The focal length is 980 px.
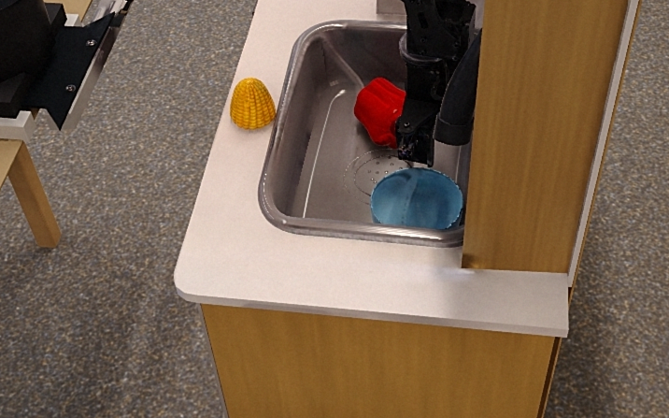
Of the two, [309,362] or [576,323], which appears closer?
[309,362]

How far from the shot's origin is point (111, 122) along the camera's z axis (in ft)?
5.489

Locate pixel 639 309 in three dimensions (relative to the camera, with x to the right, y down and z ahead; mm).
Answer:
(427, 140, 1378)

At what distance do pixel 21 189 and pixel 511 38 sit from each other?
99.3 cm

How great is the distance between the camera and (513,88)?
60.1 cm

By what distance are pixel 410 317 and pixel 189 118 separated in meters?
1.031

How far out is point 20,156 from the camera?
1349mm

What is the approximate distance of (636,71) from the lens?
5.578 feet

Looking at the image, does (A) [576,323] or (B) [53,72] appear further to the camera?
(A) [576,323]

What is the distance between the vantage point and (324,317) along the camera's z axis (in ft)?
2.650

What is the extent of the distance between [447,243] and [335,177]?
17.4 centimetres

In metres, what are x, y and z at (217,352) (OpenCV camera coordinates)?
(-0.104, 0.127, 0.873)

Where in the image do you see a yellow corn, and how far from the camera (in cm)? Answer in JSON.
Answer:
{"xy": [246, 97], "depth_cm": 82.4}

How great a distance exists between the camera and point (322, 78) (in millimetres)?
953

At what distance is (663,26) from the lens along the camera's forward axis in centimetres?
177.5

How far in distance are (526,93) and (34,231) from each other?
104.1 centimetres

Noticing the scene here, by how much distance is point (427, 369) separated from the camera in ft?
2.775

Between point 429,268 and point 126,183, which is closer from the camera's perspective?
point 429,268
